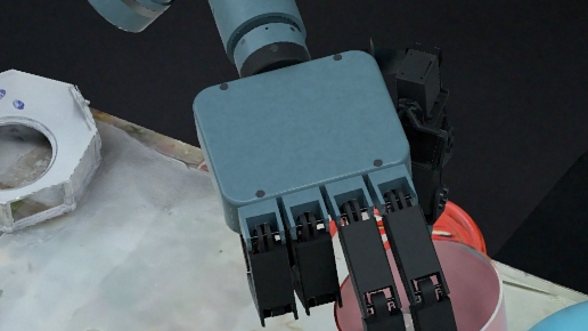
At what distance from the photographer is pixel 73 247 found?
1.809 metres

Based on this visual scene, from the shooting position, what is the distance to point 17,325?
176.6 centimetres

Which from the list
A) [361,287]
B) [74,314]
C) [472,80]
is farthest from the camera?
[472,80]

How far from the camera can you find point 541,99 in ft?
9.449

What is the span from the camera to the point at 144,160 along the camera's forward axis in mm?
1859

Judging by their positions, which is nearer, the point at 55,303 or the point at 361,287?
the point at 361,287

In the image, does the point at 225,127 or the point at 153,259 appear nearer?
the point at 225,127

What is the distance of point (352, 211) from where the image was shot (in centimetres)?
142.5

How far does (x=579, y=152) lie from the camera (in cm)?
282.6

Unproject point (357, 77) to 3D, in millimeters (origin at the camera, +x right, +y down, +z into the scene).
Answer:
(36, -50, 1474)

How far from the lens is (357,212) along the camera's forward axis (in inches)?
55.89

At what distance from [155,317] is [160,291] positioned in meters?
0.023

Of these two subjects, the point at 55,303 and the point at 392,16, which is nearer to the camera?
the point at 55,303

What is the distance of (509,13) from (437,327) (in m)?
1.582

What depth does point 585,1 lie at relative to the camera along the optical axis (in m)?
2.977

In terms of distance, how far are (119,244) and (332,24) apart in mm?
1195

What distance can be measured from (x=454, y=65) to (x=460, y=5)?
9.5 cm

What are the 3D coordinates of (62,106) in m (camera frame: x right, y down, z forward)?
(-0.164, -0.042, 1.849)

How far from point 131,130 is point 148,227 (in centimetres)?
9.3

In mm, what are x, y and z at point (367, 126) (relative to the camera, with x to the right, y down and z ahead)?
(41, -22, 1450)

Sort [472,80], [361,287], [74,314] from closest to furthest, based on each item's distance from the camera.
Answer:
[361,287] → [74,314] → [472,80]

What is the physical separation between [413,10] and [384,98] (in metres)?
1.528

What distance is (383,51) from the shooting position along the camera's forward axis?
1.481m
